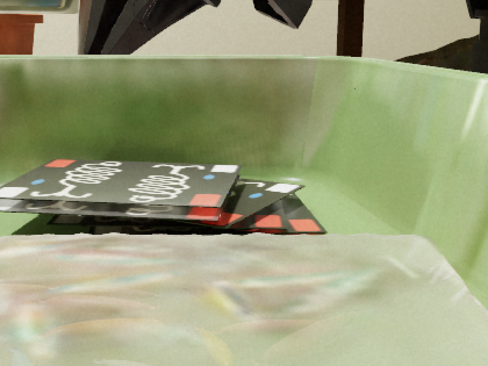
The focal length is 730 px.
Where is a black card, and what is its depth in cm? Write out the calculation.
Position in the image: (112, 188)
Edges: (13, 179), (231, 186)
Size in the image = √((231 − 13)² + (186 − 179)²) = 218 px
Physical size ≈ 6.8 cm
Distance from the camera = focal length × physical size ÷ size in the image = 730 × 6.8 ÷ 218 = 22.8 cm
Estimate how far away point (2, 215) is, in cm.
23.9
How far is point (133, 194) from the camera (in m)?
0.209
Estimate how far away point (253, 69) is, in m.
0.287
